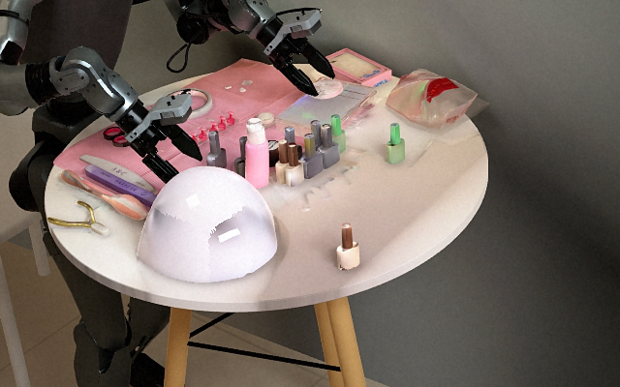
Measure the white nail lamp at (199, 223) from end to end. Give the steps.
Actual size ≈ 19.2 cm
Opposite edges: (151, 207), (276, 249)
Size in the image = √((276 - 151)² + (249 - 207)²) = 132 px
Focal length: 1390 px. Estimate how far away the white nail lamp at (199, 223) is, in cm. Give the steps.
Distance = focal length · actual size / size in the image = 1390 · 19.2 / 132 = 202.2 cm
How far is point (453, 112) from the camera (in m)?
2.283
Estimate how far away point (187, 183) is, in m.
2.008
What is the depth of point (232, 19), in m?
2.328
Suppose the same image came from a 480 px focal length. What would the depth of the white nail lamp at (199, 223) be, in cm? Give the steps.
Distance = focal length · actual size / size in the image = 480 · 19.2 / 132 = 69.8 cm
